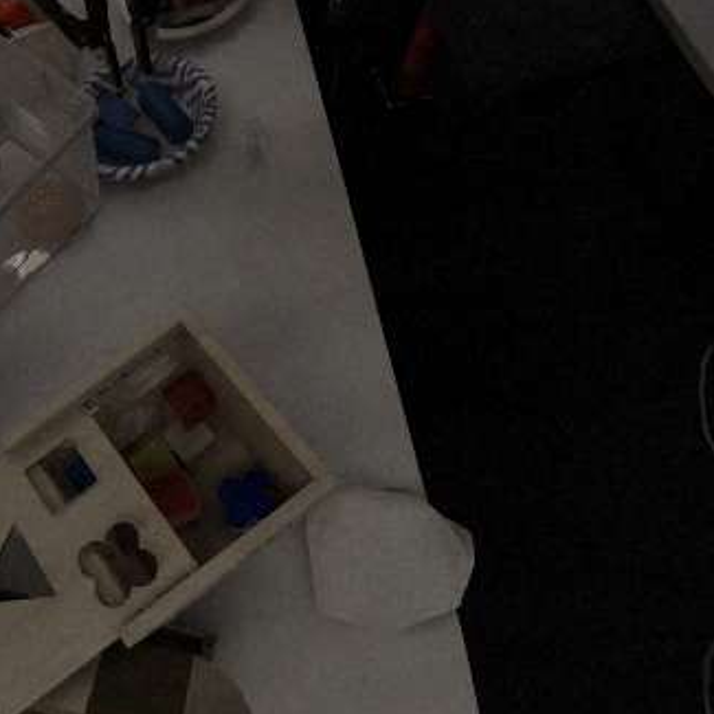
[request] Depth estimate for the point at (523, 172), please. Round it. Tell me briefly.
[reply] 1.6 metres from the camera.
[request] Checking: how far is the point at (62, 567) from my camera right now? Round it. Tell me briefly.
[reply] The camera is 0.2 metres from the point at (62, 567).
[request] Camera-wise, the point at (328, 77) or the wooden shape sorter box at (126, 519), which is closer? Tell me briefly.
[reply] I'd say the wooden shape sorter box at (126, 519).
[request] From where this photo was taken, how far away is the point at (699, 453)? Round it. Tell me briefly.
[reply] Roughly 1.4 metres.
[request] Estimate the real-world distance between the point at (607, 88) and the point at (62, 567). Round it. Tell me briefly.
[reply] ~1.8 metres
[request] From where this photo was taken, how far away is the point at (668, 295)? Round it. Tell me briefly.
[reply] 1.5 metres or so.
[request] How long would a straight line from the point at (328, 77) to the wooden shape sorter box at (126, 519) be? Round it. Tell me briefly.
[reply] About 1.6 metres.
